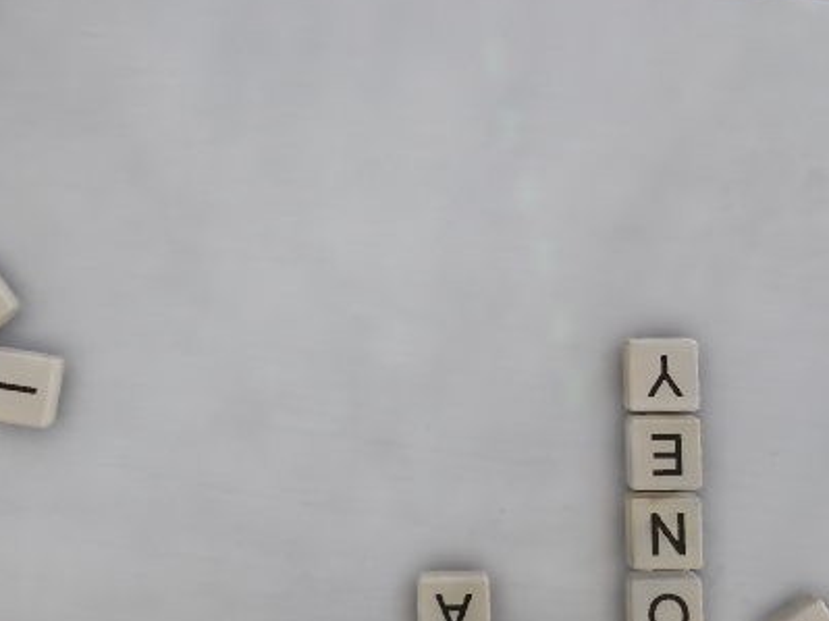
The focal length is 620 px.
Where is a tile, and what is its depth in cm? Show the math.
Position in the image: (458, 615)
Edges: (417, 610), (490, 610)
Apparent size = 490 - 417 = 73 px
Actual size ≈ 1.9 cm
Distance from the camera = focal length · actual size / apparent size = 620 · 1.9 / 73 = 16.1 cm
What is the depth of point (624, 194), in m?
0.175
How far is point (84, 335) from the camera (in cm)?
17.5
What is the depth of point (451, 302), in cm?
17.4
